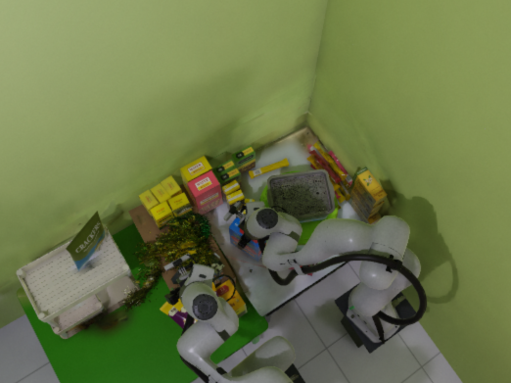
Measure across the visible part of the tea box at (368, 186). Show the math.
Real size ≈ 14.8 cm
Opposite edges: (357, 171), (380, 202)
Size in pixels = √((380 - 357)² + (202 - 171)²) = 39 px
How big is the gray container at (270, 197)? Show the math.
Real size ≈ 26.1 cm
Opposite edges: (267, 199), (333, 190)
Size in pixels = √((333 - 267)² + (199 - 190)²) = 67 px
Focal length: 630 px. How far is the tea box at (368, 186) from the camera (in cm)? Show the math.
Depth = focal length · real size / size in pixels = 630 · 14.8 / 39 = 239.1 cm
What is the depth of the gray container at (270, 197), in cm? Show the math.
Depth = focal length · real size / size in pixels = 630 · 26.1 / 67 = 245.4 cm
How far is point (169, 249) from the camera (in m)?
2.294
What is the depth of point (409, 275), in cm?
180.6
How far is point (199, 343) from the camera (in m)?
1.713
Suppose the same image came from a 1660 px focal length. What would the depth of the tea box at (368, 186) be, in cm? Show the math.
Depth = focal length · real size / size in pixels = 1660 · 14.8 / 39 = 629.9 cm
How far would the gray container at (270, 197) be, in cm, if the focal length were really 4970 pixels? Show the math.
Depth = focal length · real size / size in pixels = 4970 · 26.1 / 67 = 1936.1 cm
